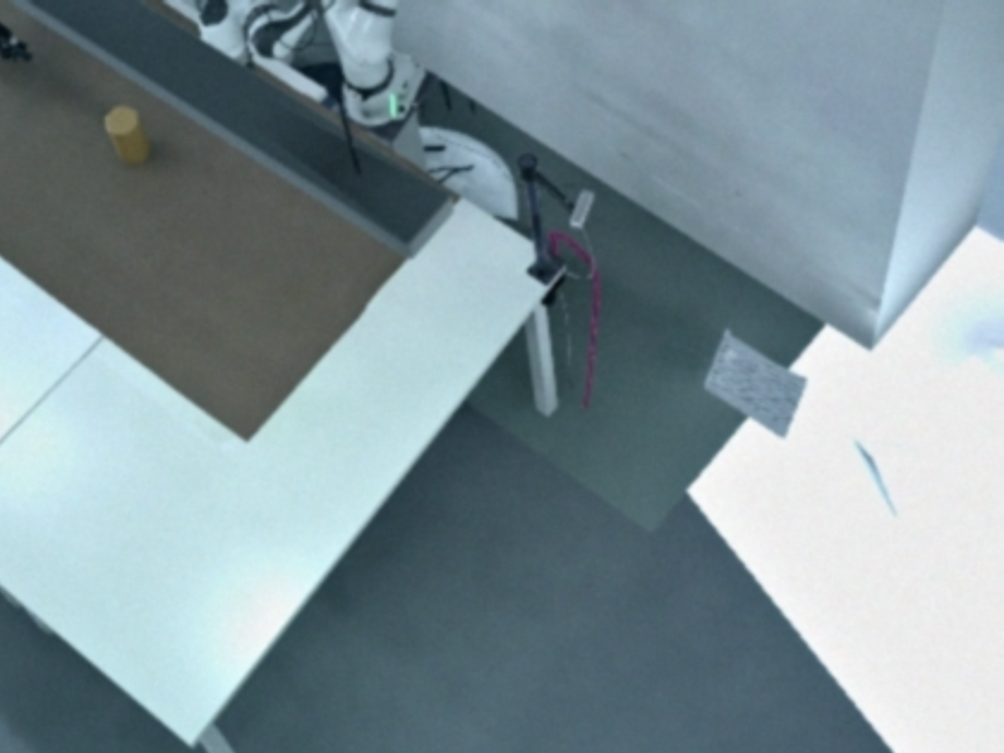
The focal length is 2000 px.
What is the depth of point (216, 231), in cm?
482.7
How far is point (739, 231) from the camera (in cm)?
528.9
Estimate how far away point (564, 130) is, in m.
5.546
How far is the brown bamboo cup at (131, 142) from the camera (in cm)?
511.9
